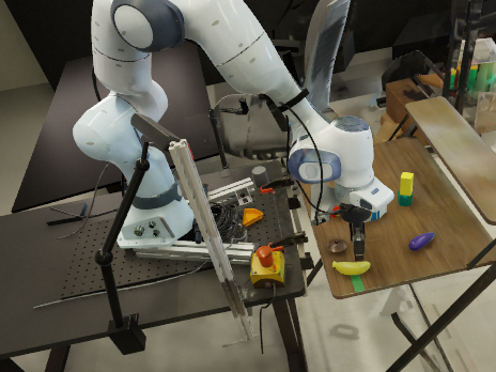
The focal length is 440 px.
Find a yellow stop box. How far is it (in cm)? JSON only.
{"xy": [262, 273], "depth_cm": 108.3}
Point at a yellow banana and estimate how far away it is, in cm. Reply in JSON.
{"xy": [359, 267], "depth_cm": 112.1}
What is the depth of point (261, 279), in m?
1.095
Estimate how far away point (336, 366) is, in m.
1.728
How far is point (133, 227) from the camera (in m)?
1.182
